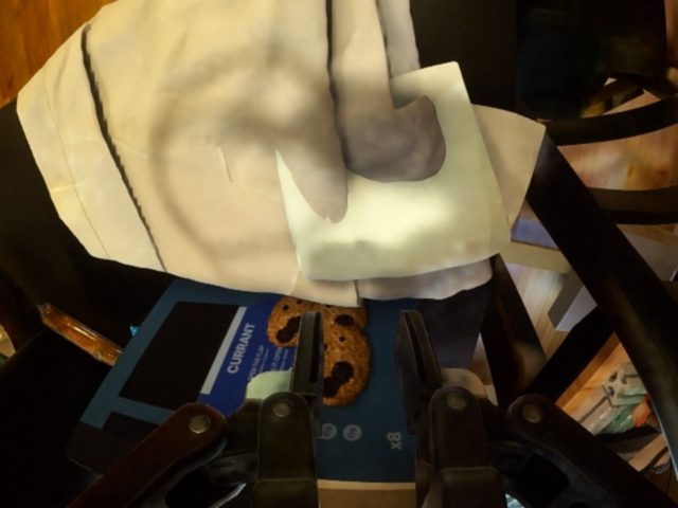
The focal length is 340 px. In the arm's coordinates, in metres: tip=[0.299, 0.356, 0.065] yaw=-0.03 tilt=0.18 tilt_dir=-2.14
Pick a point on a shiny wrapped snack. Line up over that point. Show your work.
Shiny wrapped snack: pixel (66, 326)
Going straight down, the gripper lands at: (366, 218)
Offset right in the picture ~ -0.344 m
Offset up in the picture ~ -0.160 m
Picture right, in the arm's axes = (cos(yaw), sin(yaw)) = (cos(-0.03), sin(-0.03)) = (1.000, -0.030)
Picture up, in the arm's axes = (-sin(yaw), cos(yaw)) = (0.030, 1.000)
Move = offset right * picture right + offset up * picture up = -0.344 * (1.000, -0.030) + (-0.160) * (0.030, 1.000) = (-0.349, -0.150) m
Goal = tip + move = (0.299, 0.356) + (-0.349, -0.150) = (-0.050, 0.206) m
Length of the move = sqrt((-0.349)**2 + (-0.150)**2) = 0.380 m
Lined up before moving (within 0.02 m)? 0.380 >= 0.02, so no
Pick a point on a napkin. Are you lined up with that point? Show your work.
Napkin: pixel (468, 219)
Going straight down, the gripper lands at: (366, 218)
Offset right in the picture ~ 0.053 m
Offset up in the picture ~ 0.009 m
Picture right, in the arm's axes = (cos(yaw), sin(yaw)) = (cos(-0.03), sin(-0.03)) = (1.000, -0.030)
Picture up, in the arm's axes = (-sin(yaw), cos(yaw)) = (0.030, 1.000)
Move = offset right * picture right + offset up * picture up = 0.053 * (1.000, -0.030) + 0.009 * (0.030, 1.000) = (0.053, 0.007) m
Goal = tip + move = (0.299, 0.356) + (0.053, 0.007) = (0.352, 0.363) m
Length of the move = sqrt(0.053**2 + 0.007**2) = 0.053 m
Lined up (within 0.02 m)? 0.053 >= 0.02, so no
